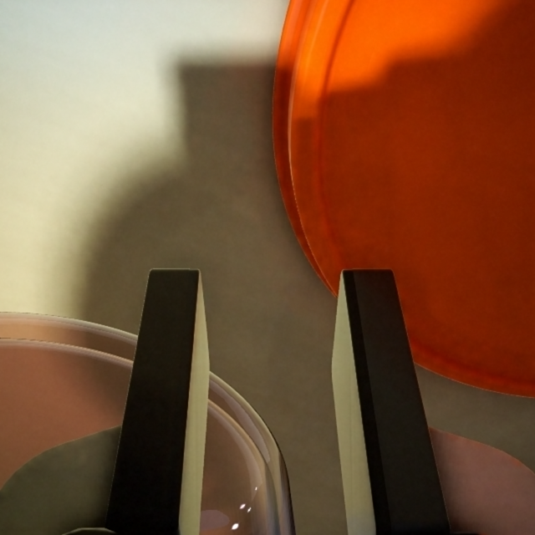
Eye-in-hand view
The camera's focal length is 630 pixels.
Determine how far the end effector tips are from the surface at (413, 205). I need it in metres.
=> 0.050 m.
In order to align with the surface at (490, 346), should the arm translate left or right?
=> Right.
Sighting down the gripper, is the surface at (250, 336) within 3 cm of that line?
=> No.
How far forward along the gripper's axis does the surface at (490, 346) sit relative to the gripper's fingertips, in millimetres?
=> 40 mm.
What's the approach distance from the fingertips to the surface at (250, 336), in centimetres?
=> 4.6 cm.
